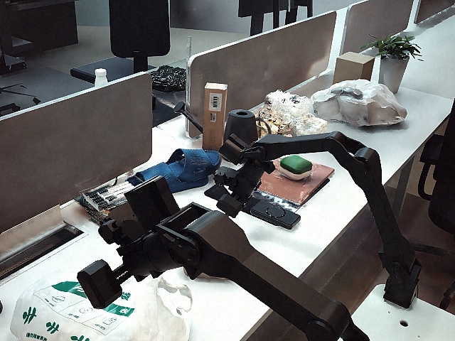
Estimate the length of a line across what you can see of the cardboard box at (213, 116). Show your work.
Actual size: about 7.1 cm
Endpoints: (203, 116), (224, 118)
Apparent size = sqrt((224 - 203)^2 + (118 - 116)^2) = 21 px
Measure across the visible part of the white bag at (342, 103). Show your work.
Actual size: about 38.0 cm
Endpoints: (311, 104), (398, 102)
Apparent size = sqrt((398 - 311)^2 + (104 - 102)^2) = 87 px
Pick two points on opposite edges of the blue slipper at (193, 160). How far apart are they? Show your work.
Actual size: about 10.7 cm
Endpoints: (193, 149), (193, 181)
Apparent size = 181 - 149 = 32 px
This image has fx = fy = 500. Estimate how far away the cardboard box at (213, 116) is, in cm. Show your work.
Distance from the camera = focal length * actual size / apparent size = 500 * 7.1 / 21 = 169.0 cm
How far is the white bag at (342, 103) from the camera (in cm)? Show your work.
Distance from the camera = focal length * actual size / apparent size = 500 * 38.0 / 87 = 218.4 cm
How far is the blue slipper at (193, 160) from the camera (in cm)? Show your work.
Distance from the camera = focal length * actual size / apparent size = 500 * 10.7 / 32 = 167.2 cm
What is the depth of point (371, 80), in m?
2.752
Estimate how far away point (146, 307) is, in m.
1.000
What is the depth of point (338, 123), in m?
2.209
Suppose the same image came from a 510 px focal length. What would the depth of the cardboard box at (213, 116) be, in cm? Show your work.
Distance from the camera = focal length * actual size / apparent size = 510 * 7.1 / 21 = 172.4 cm
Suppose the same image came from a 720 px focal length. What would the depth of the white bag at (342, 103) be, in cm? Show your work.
Distance from the camera = focal length * actual size / apparent size = 720 * 38.0 / 87 = 314.5 cm
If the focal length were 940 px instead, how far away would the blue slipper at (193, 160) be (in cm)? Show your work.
Distance from the camera = focal length * actual size / apparent size = 940 * 10.7 / 32 = 314.3 cm
